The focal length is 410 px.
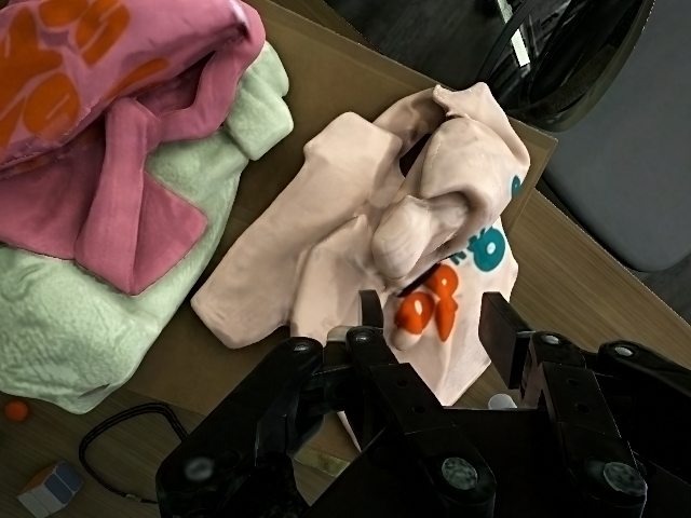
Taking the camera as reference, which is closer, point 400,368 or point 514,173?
point 400,368

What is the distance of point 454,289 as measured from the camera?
29.6 cm

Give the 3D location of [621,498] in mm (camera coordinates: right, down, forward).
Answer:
(45, 39, 66)

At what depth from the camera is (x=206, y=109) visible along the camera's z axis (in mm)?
257

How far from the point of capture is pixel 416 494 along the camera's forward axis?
0.074 metres

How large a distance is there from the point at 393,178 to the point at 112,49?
176 millimetres

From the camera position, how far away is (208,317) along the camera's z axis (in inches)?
12.45

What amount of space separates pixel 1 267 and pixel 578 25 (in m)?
0.751

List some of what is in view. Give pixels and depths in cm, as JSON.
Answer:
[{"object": "small puzzle cube", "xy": [64, 487], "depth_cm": 67.8}, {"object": "black looped cord", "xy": [90, 469], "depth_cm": 69.8}]

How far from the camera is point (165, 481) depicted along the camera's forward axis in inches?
2.92

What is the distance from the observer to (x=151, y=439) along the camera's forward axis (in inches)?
27.06

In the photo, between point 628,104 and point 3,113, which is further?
point 628,104

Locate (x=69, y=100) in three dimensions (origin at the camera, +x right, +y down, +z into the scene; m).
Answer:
(-0.149, -0.085, 0.219)

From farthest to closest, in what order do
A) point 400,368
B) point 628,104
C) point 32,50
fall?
point 628,104
point 32,50
point 400,368

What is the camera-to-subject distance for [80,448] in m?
0.686

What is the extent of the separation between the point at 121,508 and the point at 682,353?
98.0 centimetres

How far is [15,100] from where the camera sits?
225 mm

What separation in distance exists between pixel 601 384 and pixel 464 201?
13.0 centimetres
